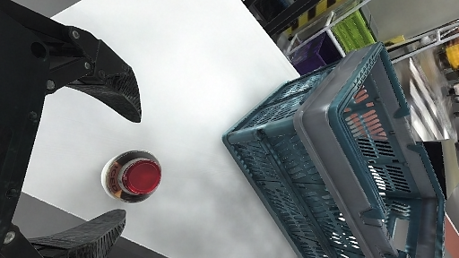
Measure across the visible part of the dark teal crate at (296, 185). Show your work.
Real size ≈ 38.9 cm
Edges: (264, 206), (423, 144)
Size in the image = √((423 − 264)² + (206 − 144)²) = 171 px
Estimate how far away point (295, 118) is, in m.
0.281
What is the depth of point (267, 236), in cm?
47.1
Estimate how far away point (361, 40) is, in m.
1.590
